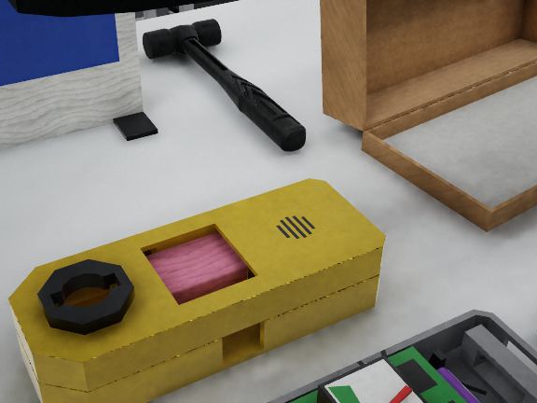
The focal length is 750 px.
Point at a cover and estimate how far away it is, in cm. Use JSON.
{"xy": [129, 334], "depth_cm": 34.5}
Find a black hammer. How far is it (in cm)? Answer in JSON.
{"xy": [274, 125], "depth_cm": 54.6}
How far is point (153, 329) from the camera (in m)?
0.35
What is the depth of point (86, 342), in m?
0.34
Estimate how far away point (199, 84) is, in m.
0.64
